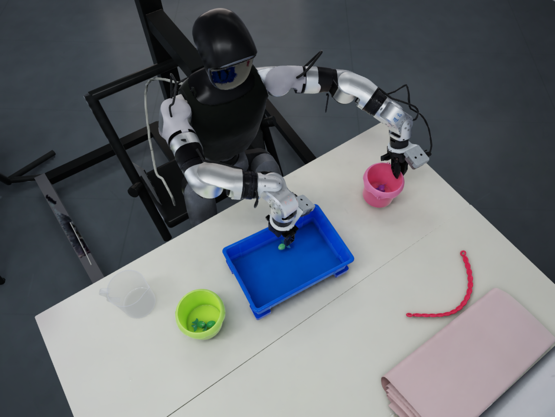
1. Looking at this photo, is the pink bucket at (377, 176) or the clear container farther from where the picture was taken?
the pink bucket
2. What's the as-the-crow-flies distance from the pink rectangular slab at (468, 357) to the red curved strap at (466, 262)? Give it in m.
0.274 meters
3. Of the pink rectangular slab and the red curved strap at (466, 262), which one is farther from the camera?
the red curved strap
